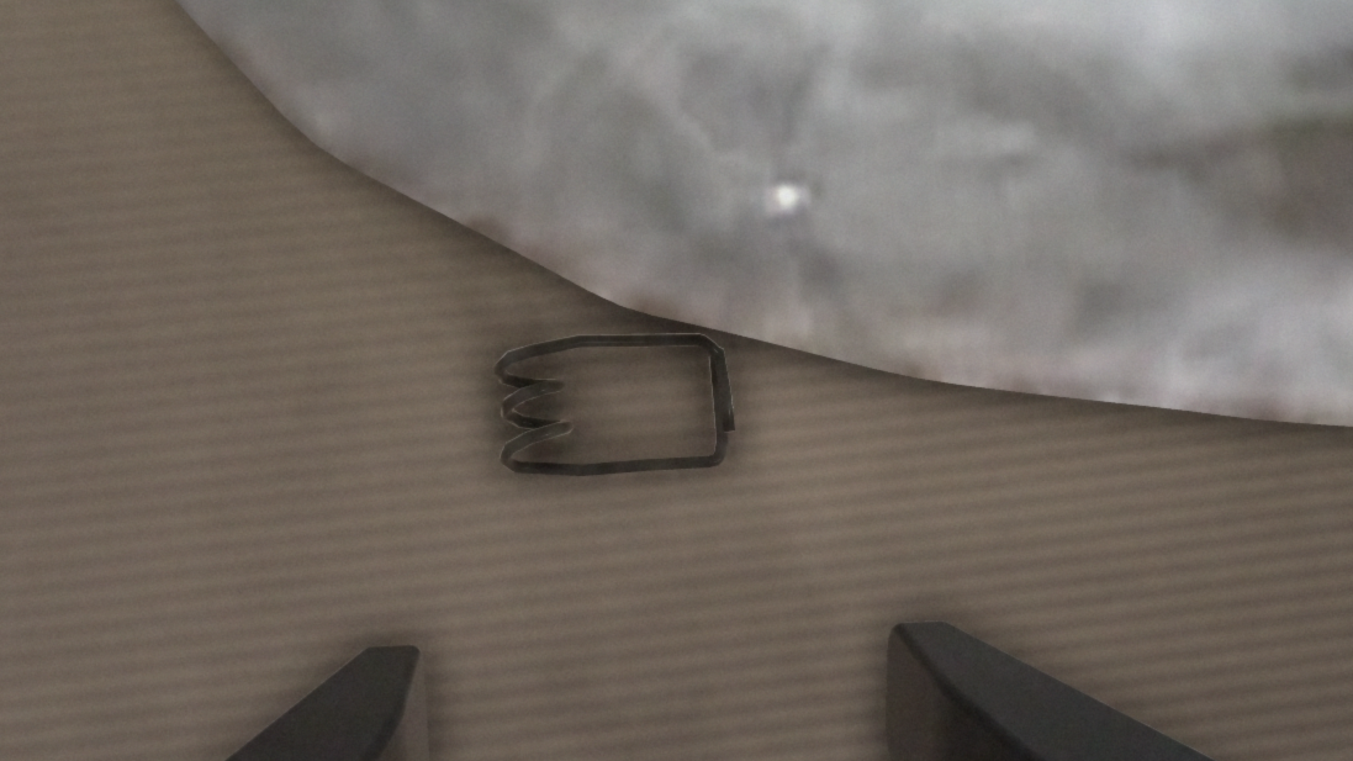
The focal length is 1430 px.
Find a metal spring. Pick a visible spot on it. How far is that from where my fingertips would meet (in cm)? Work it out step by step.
Where the fingertips would meet: pixel (657, 701), depth ~ 10.8 cm
Metal spring: pixel (725, 418), depth ~ 12.8 cm
Ahead = object depth - fingertip depth = 12.8 - 10.8 = 2.0 cm
Right of the fingertips ~ 0.7 cm
Down from the fingertips ~ -1.9 cm
Straight-line distance = sqrt(ahead**2 + right**2 + down**2) = sqrt(2.0**2 + 0.7**2 + (-1.9)**2) = 2.8 cm
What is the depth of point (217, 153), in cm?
13.5
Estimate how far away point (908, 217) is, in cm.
11.7
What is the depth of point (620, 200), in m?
0.112
